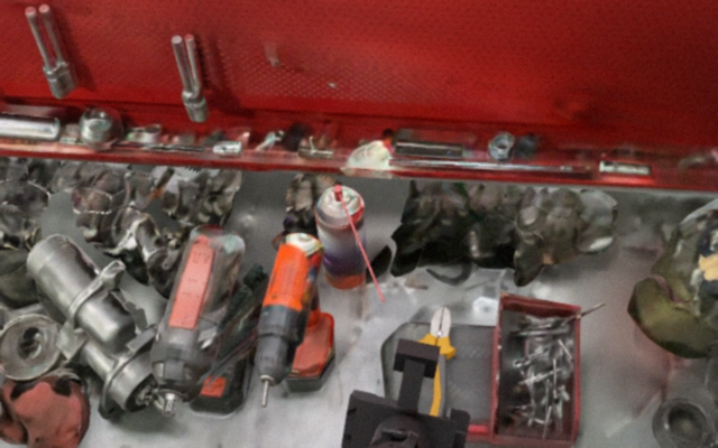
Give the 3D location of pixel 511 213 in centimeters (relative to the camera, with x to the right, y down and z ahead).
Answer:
(19.2, -1.3, 127.6)

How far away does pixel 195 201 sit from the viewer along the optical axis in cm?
128.8

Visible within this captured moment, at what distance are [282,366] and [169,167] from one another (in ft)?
1.322

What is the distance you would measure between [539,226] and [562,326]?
149 millimetres

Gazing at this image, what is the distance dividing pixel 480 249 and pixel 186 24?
457 millimetres

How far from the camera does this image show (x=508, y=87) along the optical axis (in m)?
1.185

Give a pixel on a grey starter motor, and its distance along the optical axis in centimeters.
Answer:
(122, 342), 113.7 centimeters

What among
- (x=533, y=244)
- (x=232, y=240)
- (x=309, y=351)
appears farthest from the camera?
(x=533, y=244)

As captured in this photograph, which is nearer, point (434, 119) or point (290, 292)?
point (290, 292)

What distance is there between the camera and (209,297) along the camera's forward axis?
3.471ft

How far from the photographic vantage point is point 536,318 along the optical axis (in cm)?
117.2

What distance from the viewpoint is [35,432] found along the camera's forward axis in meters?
1.157

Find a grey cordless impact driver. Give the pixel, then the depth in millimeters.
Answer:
[194,322], 1036 millimeters

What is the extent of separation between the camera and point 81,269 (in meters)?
1.135

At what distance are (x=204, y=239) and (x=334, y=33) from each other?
27.2 cm

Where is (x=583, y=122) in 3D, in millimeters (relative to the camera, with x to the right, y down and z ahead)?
(274, -124, 1230)

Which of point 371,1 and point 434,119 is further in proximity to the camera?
point 434,119

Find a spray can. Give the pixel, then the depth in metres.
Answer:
[334,222], 1.155 metres

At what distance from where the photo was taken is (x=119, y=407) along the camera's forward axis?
1213 millimetres

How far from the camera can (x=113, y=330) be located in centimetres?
111.4
